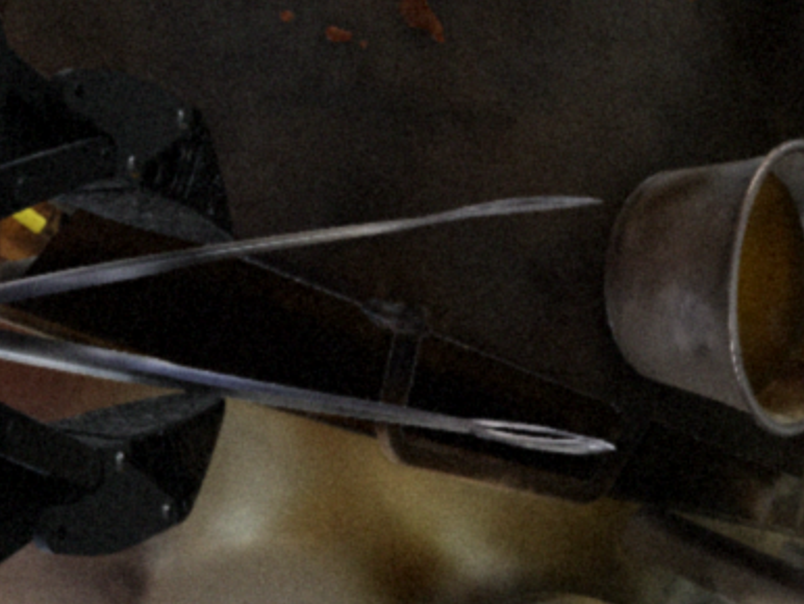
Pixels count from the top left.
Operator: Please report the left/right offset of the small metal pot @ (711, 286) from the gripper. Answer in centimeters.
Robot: 18.6 centimetres to the right
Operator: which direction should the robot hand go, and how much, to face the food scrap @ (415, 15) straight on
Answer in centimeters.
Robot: 5.0 centimetres to the right, 14.1 centimetres up
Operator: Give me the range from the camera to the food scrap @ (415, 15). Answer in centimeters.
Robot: 27.3 centimetres
